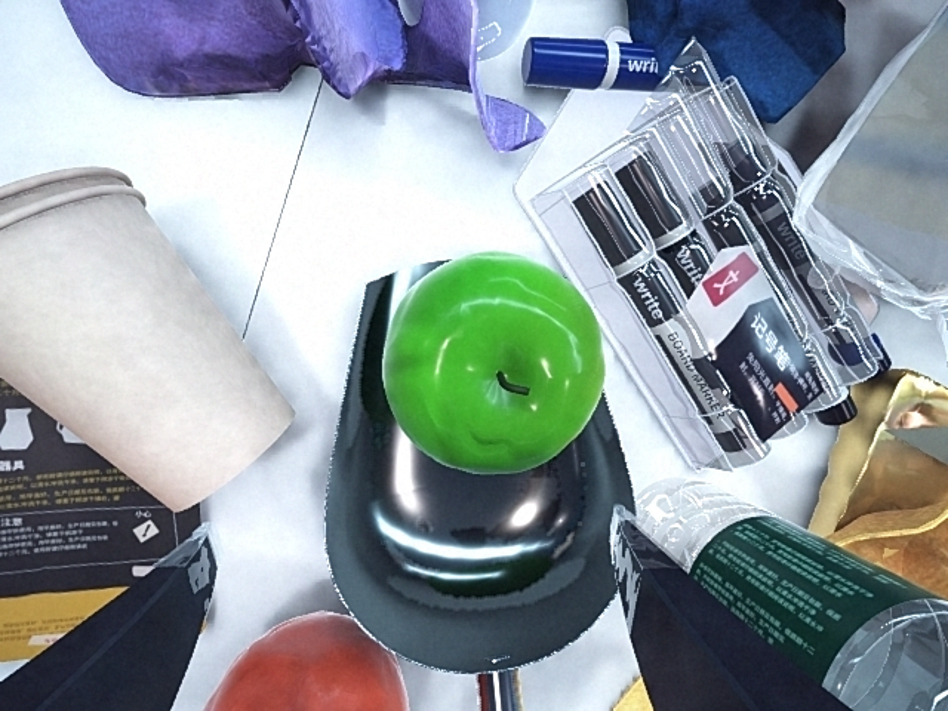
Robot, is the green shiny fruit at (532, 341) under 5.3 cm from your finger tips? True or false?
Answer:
false
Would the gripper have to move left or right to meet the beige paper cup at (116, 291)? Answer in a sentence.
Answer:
Relative to the gripper, the beige paper cup at (116, 291) is on the left.
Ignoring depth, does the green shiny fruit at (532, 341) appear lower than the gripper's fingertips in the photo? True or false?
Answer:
False.
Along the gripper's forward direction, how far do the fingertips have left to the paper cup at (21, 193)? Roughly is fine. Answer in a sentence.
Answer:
Depth-wise, along the approach, the paper cup at (21, 193) lies in front of the fingers by 6 cm.
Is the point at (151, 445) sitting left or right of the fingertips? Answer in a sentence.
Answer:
In this image, the point at (151, 445) sits on the gripper's left.
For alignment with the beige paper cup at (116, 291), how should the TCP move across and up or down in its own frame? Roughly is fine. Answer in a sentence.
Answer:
In the end effector's frame, pointing the fingers straight at the beige paper cup at (116, 291) calls for a shift of 9 cm to the left and 4 cm up.
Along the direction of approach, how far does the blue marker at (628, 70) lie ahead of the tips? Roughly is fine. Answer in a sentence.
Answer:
The forward distance from the fingertips along the approach axis to the blue marker at (628, 70) is 16 cm.
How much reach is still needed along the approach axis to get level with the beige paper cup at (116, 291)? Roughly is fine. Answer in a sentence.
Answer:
The along-axis distance from the fingertips to the beige paper cup at (116, 291) works out to 6 cm.
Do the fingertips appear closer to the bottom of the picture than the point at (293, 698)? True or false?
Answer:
False.
